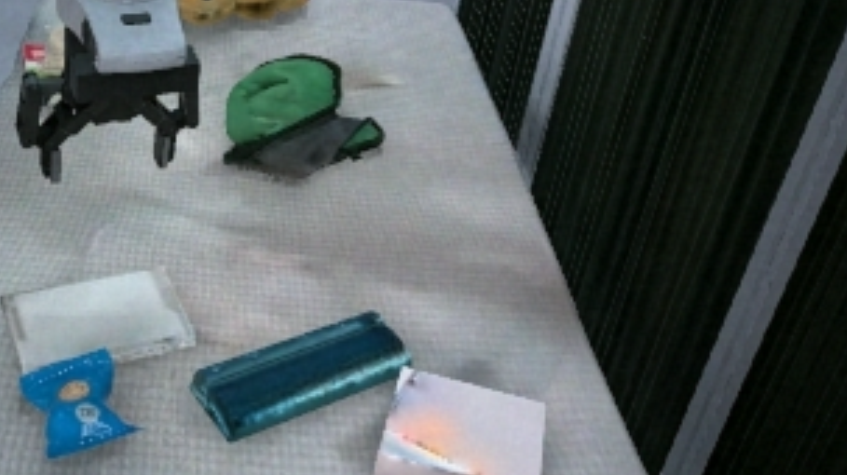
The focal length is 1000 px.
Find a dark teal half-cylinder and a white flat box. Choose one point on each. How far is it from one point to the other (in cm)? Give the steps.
Dark teal half-cylinder: pixel (378, 353), depth ≈ 84.4 cm
White flat box: pixel (93, 311), depth ≈ 85.5 cm
Offset in the image plane ≈ 24.7 cm
Depth offset = 85.5 − 84.4 = 1.1 cm
Total distance = √(offset in the image plane² + depth offset²) = √(24.7² + 1.1²) = 24.7 cm
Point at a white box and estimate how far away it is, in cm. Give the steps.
Pixel: (482, 468)
Edges: (385, 421), (541, 463)
Size in the image = √((541 − 385)² + (463 − 421)²) = 162 px
Physical size ≈ 12.2 cm
Depth = focal length × physical size ÷ size in the image = 1000 × 12.2 ÷ 162 = 75.3 cm
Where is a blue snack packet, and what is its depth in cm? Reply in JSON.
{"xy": [65, 392], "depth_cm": 74.1}
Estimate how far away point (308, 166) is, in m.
1.103
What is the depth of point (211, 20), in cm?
136.2
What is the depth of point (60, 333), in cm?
82.6
